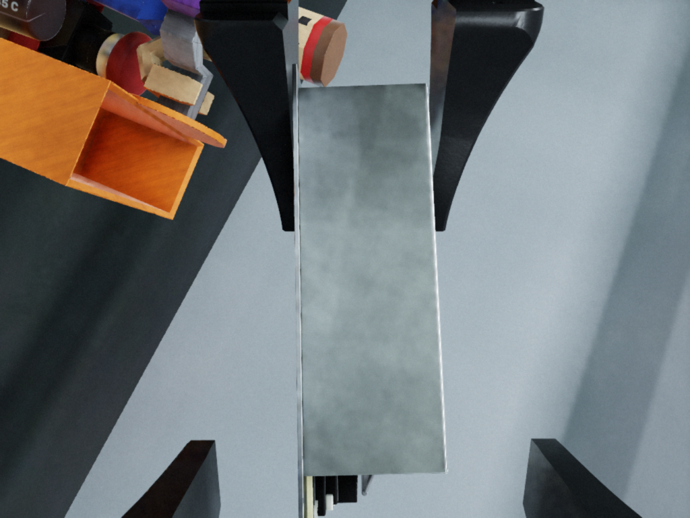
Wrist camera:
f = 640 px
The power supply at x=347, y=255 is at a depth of 17.4 cm.
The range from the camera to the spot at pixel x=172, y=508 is 12.6 cm.
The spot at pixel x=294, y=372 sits 79.9 cm from the camera.
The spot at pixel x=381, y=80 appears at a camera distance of 94.2 cm.
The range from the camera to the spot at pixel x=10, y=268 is 47.4 cm.
